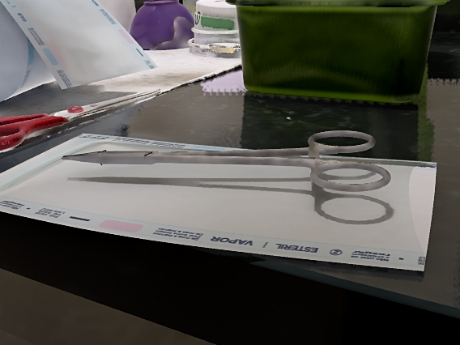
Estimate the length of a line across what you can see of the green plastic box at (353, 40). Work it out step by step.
True span ~ 12.9 cm
Edge pixels: (238, 40), (430, 40)
Span in pixels = 430 - 238 = 192 px
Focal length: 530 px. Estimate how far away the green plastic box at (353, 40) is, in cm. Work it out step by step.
Distance = focal length * true span / span in pixels = 530 * 12.9 / 192 = 35.6 cm
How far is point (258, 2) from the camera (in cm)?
35.3
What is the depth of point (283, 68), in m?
0.374
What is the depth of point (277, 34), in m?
0.365
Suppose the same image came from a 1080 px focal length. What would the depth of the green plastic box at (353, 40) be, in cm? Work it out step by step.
Distance = focal length * true span / span in pixels = 1080 * 12.9 / 192 = 72.6 cm
